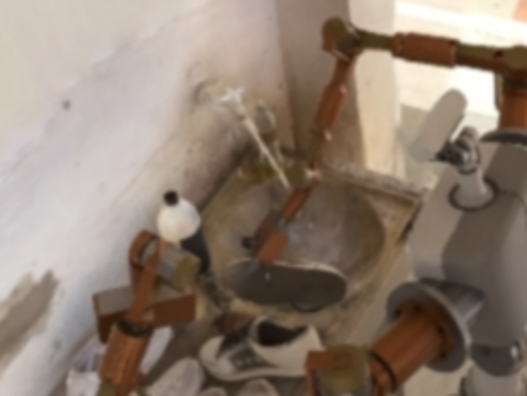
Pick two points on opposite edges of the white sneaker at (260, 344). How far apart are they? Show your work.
True size: about 13.2 cm
Edge pixels: (258, 316), (263, 376)
Size in the image = sqrt((263 - 258)^2 + (376 - 316)^2) = 60 px
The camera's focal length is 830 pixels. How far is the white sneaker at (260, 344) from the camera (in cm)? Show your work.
Distance from the camera = focal length * true size / size in the image = 830 * 13.2 / 60 = 182.6 cm
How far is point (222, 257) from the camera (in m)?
2.087
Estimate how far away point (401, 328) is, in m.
1.322
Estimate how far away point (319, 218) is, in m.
2.217
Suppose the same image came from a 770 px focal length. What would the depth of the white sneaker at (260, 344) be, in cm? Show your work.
Distance from the camera = focal length * true size / size in the image = 770 * 13.2 / 60 = 169.4 cm
